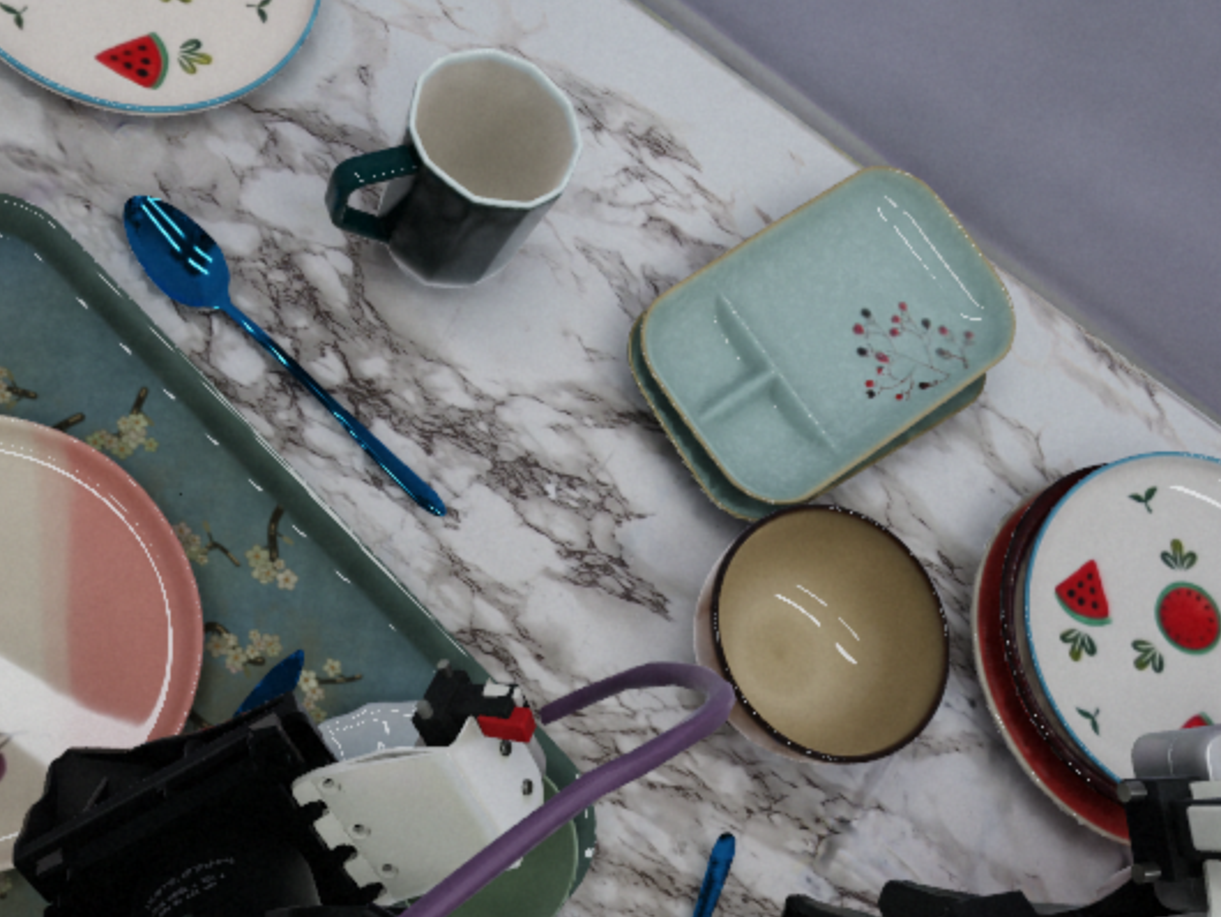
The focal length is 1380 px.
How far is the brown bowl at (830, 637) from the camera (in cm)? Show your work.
Actual size ≈ 13.0 cm
Edge pixels: (759, 518), (887, 755)
Size in the image = sqrt((887 - 759)^2 + (755 - 518)^2) = 269 px
Distance = focal length * actual size / size in the image = 1380 * 13.0 / 269 = 66.7 cm
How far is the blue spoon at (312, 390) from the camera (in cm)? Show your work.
Actual size ≈ 22.1 cm
Edge pixels: (124, 203), (437, 515)
Size in the image = sqrt((437 - 124)^2 + (515 - 203)^2) = 442 px
Distance = focal length * actual size / size in the image = 1380 * 22.1 / 442 = 69.0 cm
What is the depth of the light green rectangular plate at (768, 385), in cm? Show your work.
Actual size ≈ 13.6 cm
Edge pixels: (758, 230), (900, 434)
Size in the image = sqrt((900 - 758)^2 + (434 - 230)^2) = 249 px
Distance = focal length * actual size / size in the image = 1380 * 13.6 / 249 = 75.4 cm
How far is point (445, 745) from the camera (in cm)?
43.2
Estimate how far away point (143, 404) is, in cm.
67.2
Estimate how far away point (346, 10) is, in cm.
77.6
